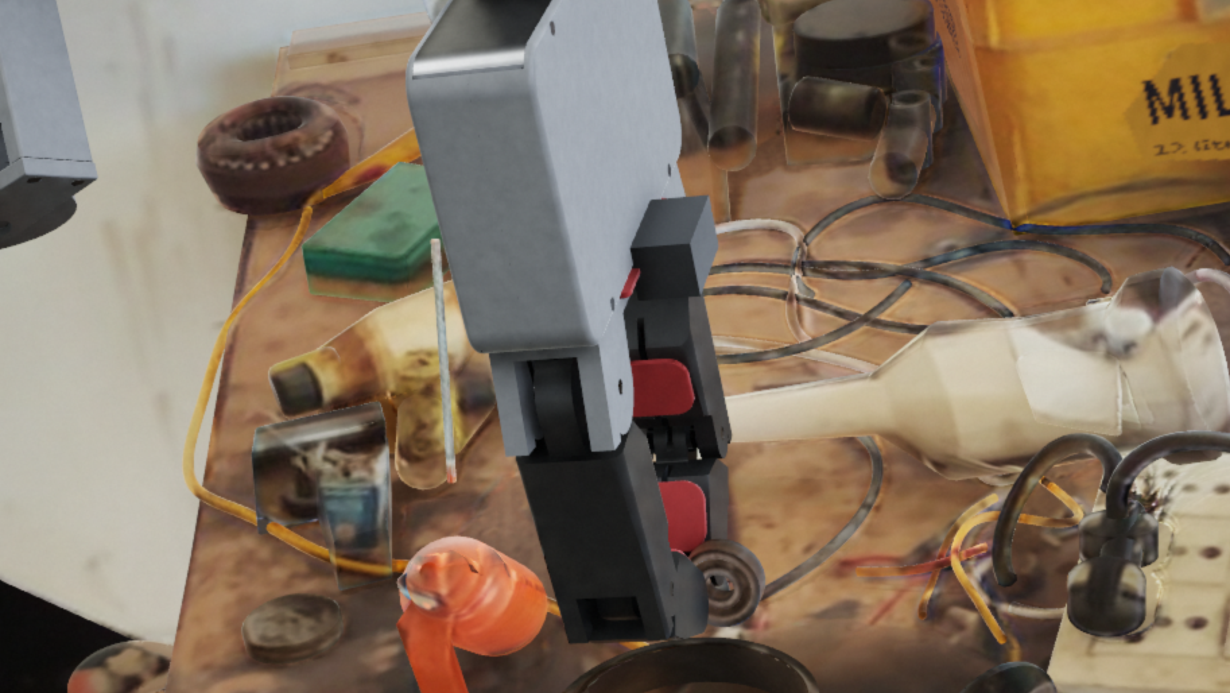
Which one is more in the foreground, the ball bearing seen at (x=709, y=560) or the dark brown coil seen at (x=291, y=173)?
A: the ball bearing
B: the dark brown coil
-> A
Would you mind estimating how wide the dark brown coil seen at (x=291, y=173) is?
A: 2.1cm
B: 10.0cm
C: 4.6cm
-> B
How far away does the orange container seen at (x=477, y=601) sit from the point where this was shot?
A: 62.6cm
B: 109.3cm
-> B
